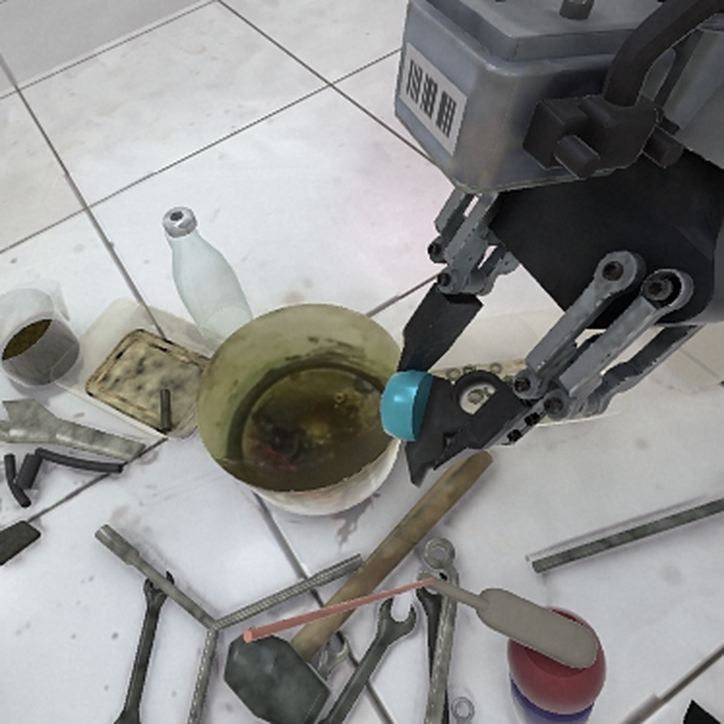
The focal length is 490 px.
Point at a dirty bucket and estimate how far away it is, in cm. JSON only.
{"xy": [264, 430], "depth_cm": 45.1}
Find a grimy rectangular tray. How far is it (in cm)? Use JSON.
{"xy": [138, 372], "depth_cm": 50.9}
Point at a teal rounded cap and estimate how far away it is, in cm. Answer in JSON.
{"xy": [409, 415], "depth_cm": 21.1}
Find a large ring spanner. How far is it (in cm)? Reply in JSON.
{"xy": [442, 653], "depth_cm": 33.8}
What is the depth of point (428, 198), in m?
0.57
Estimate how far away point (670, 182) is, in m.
0.12
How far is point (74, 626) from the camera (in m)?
0.40
